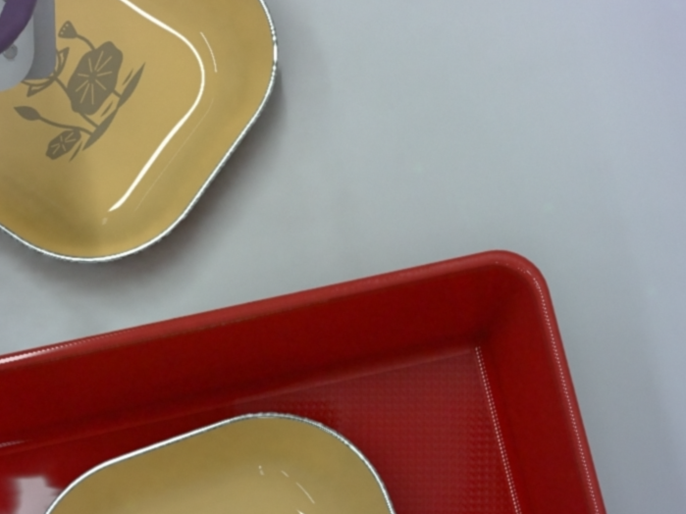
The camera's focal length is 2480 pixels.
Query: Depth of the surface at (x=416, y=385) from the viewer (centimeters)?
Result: Around 99.3cm
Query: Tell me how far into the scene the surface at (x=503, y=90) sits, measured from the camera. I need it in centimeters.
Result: Around 102.9cm
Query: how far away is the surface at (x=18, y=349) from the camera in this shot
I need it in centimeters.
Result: Around 98.7cm
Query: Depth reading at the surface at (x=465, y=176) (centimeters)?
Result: Around 101.9cm
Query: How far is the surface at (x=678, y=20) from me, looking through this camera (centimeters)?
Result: Around 104.3cm
